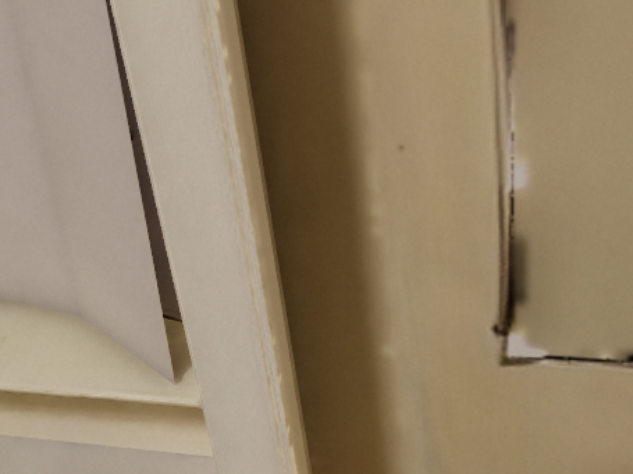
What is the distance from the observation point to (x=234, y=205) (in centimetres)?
18.6

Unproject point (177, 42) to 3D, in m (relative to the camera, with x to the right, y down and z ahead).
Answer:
(-0.033, -0.046, 0.168)

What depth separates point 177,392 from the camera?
264mm

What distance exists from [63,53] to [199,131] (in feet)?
0.325

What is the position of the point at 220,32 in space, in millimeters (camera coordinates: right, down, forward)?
(-23, -48, 169)

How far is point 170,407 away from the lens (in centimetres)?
38.8

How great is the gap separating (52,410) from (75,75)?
0.774 feet

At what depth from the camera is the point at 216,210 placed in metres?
0.187

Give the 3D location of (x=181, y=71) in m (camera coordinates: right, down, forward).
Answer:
(-0.032, -0.040, 0.172)

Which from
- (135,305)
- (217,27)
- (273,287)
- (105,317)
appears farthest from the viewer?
(105,317)

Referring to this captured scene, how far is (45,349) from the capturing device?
0.983 ft

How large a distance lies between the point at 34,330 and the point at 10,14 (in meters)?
0.133

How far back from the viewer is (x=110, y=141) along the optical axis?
0.243m

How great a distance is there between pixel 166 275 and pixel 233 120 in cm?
12.8

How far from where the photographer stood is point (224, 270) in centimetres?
19.6

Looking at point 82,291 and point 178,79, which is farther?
point 82,291

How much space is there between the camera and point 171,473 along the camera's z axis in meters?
0.390

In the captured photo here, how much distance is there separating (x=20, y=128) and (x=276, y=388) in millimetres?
160

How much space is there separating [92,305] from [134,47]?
15.7 cm

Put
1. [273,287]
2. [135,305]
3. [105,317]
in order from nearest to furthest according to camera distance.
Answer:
[273,287], [135,305], [105,317]

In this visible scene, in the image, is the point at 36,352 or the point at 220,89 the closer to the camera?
the point at 220,89

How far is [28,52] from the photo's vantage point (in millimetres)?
269

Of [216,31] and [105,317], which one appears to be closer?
[216,31]
